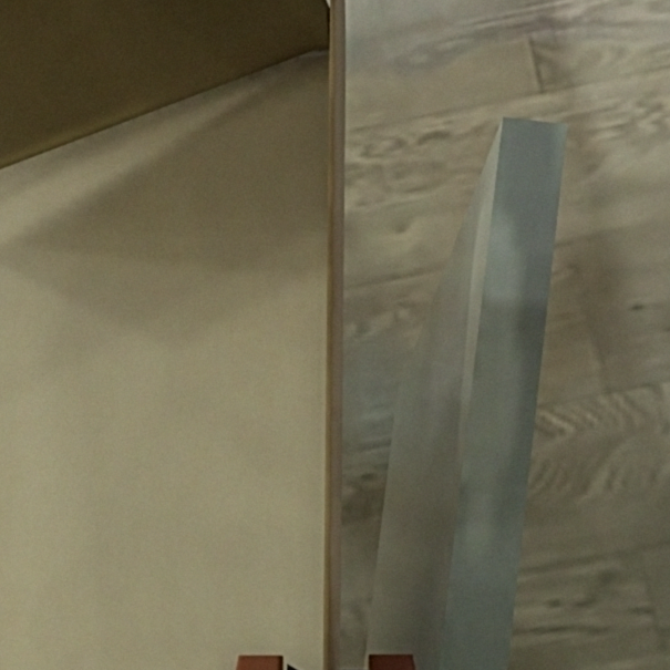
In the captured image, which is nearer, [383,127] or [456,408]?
[456,408]

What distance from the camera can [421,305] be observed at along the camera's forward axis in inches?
41.51

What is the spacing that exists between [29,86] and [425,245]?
0.934 m

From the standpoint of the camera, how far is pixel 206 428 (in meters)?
0.160

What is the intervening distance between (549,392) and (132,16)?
3.088ft

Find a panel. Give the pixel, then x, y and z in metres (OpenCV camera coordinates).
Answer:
(446, 514), at (0.030, 0.048, 0.274)

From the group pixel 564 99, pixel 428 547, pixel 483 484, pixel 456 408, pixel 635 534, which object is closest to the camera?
pixel 483 484

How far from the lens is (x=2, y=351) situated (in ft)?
0.566

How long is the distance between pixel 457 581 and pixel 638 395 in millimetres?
837

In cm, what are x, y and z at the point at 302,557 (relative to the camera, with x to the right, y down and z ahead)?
(-0.5, 3.3, 15.3)

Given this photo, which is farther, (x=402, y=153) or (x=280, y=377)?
(x=402, y=153)

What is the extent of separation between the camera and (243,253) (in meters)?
0.163

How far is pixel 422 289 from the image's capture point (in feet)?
3.467

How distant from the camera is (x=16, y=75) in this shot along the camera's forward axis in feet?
0.447

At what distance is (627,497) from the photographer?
102.1 cm

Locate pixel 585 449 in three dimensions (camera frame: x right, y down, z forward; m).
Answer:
(0.249, 0.113, 1.029)

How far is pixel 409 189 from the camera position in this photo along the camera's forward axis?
107.3cm

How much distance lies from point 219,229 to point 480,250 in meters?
0.126
